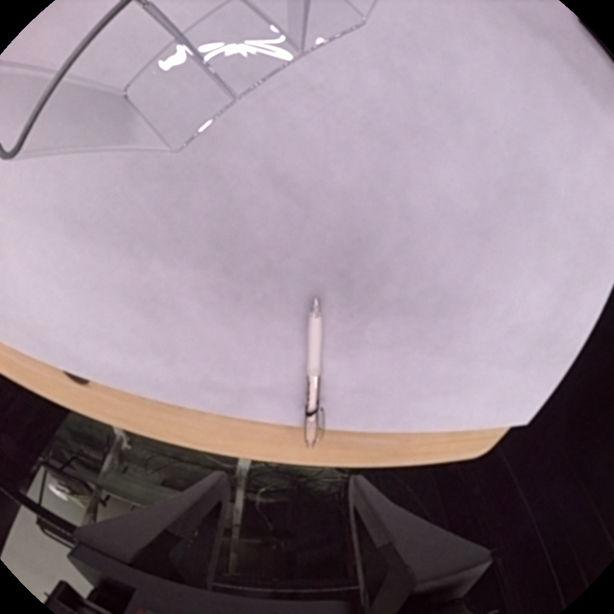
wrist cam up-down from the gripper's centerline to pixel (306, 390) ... Up 0.018 m.
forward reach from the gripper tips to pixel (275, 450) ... 0.144 m.
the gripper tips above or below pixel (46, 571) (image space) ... Above.
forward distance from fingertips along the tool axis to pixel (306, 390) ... 0.076 m.
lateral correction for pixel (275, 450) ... Left.
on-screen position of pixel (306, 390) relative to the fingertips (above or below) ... Above.
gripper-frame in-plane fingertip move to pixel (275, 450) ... Left 0.025 m / down 0.085 m.
